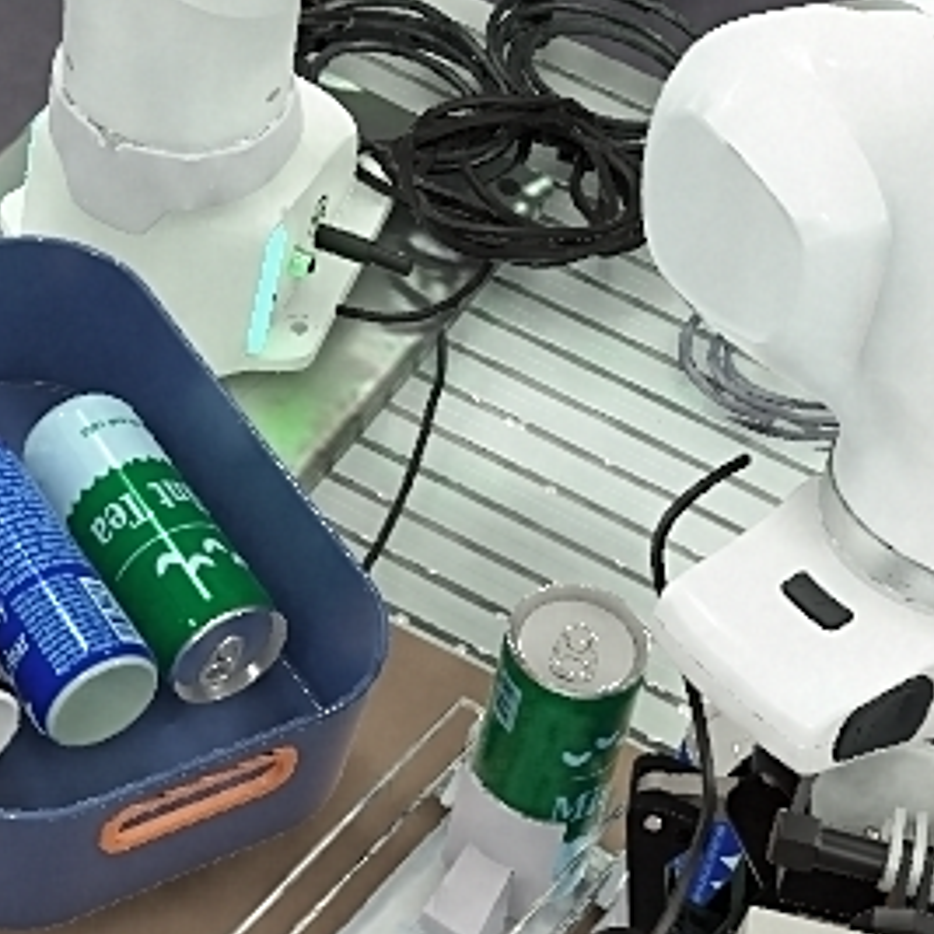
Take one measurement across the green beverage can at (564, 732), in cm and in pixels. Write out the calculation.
Real span ≈ 5.1 cm
Endpoints: (486, 710), (622, 749)
Span in the image = √((622 − 486)² + (749 − 710)²) = 141 px
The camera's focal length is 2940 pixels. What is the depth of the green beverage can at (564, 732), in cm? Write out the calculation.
Depth = focal length × real span ÷ span in the image = 2940 × 5.1 ÷ 141 = 106.3 cm
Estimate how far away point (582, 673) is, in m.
1.042
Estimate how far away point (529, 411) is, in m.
1.524
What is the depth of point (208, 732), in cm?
116.9
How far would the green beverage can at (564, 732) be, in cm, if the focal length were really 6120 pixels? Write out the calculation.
Depth = focal length × real span ÷ span in the image = 6120 × 5.1 ÷ 141 = 221.4 cm
